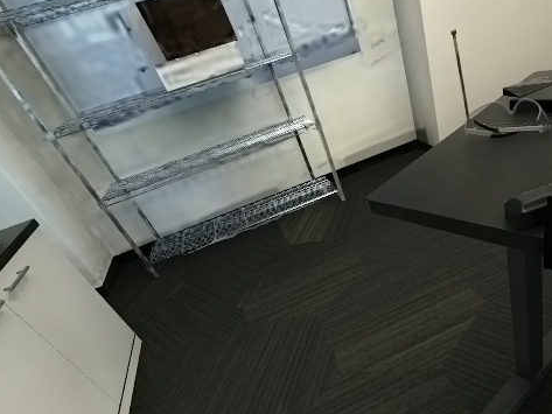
Depth reading at the clear safety glasses near (488, 112)?
Approximately 65 cm.
Which has the larger depth value, the spot at pixel (428, 241) or the spot at pixel (88, 370)?
The spot at pixel (428, 241) is farther.
what is distance of the spot at pixel (461, 384) to the camera
Its depth is about 103 cm.
Okay, how far behind the spot at pixel (293, 359) does the spot at pixel (402, 233) sit?
Just about 49 cm.
distance the clear safety glasses near (488, 112) and the spot at pixel (428, 241)
Roughly 126 cm in a straight line.
camera to the spot at pixel (41, 288) distance pls
Looks like 156 cm.
Estimate how far from the lens the spot at pixel (509, 310) is.
Close to 119 cm.
